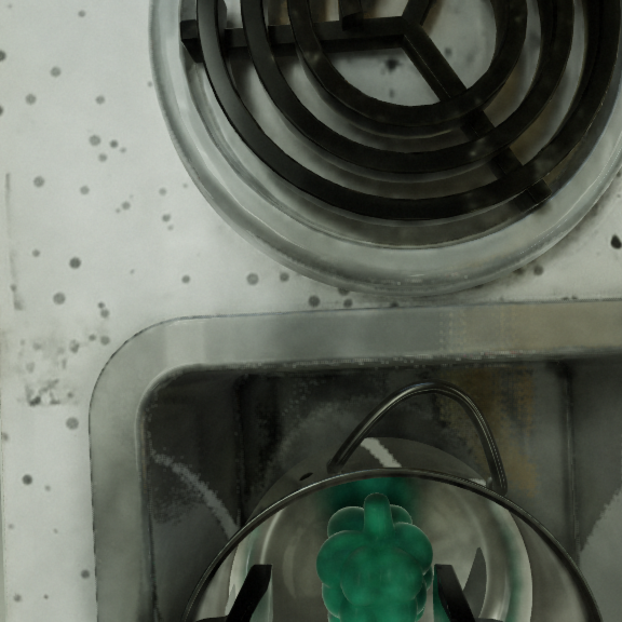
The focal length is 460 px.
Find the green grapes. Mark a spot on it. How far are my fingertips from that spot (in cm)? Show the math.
Where the fingertips would meet: at (354, 582), depth ≈ 16.1 cm
Green grapes: at (361, 575), depth ≈ 14.9 cm
Ahead = object depth - fingertip depth = 14.9 - 16.1 = -1.2 cm
Right of the fingertips ≈ 0.2 cm
Down from the fingertips ≈ -1.0 cm
Straight-line distance = √(ahead² + right² + down²) = √((-1.2)² + 0.2² + (-1.0)²) = 1.6 cm
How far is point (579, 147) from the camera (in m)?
0.123
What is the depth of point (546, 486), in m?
0.194
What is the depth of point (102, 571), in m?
0.120
